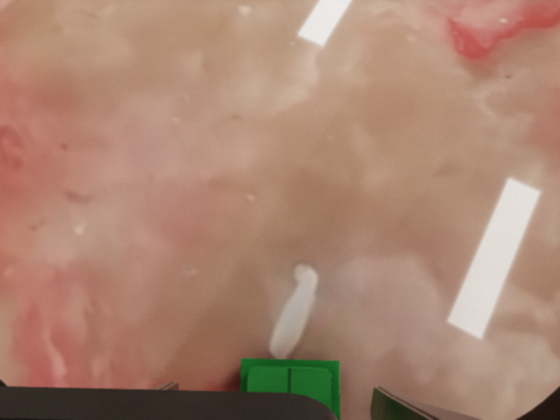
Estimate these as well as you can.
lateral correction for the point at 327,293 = Right
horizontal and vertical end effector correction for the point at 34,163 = 10 cm to the left; 4 cm up
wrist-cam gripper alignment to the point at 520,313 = 9 cm to the right; 0 cm up
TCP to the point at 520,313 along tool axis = 3 cm
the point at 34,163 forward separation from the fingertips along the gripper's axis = 9 cm
